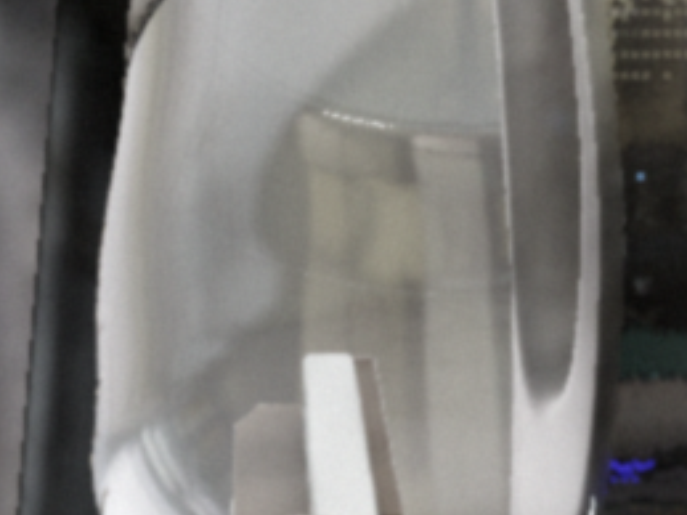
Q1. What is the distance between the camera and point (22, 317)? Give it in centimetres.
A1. 27.3 cm

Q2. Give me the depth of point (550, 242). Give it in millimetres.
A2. 195 mm

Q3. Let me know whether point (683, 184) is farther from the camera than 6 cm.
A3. yes

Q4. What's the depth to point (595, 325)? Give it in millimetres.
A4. 142 mm

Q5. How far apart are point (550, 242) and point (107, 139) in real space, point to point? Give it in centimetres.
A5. 15.3 cm

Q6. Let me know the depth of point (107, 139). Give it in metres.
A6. 0.327 m

